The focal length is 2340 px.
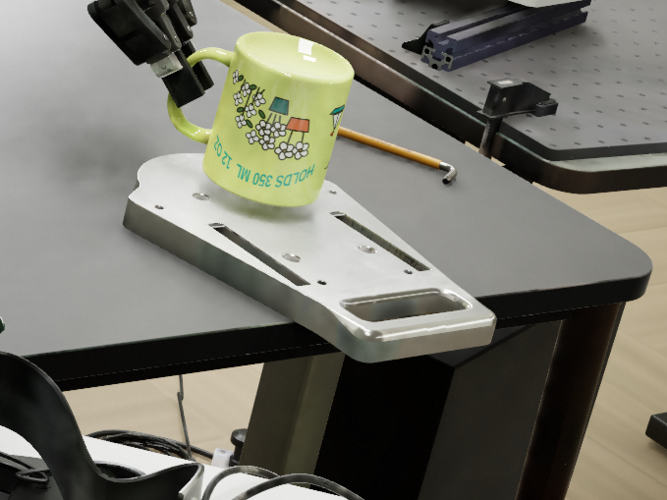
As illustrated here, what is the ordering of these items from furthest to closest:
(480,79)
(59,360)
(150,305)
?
(480,79)
(150,305)
(59,360)

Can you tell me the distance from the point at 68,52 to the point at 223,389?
1.319 metres

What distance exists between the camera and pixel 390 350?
149.5 centimetres

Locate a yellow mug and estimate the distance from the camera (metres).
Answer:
(283, 138), 1.584 metres

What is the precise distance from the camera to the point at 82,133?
175.2 cm

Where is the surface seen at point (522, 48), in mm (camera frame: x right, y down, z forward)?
(177, -189, 2197)

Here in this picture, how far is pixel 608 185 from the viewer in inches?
77.57

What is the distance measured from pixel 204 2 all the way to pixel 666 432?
140.4 centimetres

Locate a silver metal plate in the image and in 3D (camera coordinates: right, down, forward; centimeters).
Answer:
(292,268), at (-2.7, 1.2, 154.7)

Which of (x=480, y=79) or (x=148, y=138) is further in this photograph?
(x=480, y=79)

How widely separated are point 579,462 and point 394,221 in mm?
1571

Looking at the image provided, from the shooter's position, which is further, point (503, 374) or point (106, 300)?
point (503, 374)

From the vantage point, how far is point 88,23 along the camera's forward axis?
2006 mm

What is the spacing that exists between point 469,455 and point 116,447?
126.0cm

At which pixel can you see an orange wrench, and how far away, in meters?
(361, 137), 1.878 meters

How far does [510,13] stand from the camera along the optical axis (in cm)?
219.5

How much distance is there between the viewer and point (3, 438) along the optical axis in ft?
4.357

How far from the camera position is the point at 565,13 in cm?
225.9

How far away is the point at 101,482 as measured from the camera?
46.53 inches

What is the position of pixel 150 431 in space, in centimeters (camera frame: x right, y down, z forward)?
(-23.6, 23.5, 302.1)
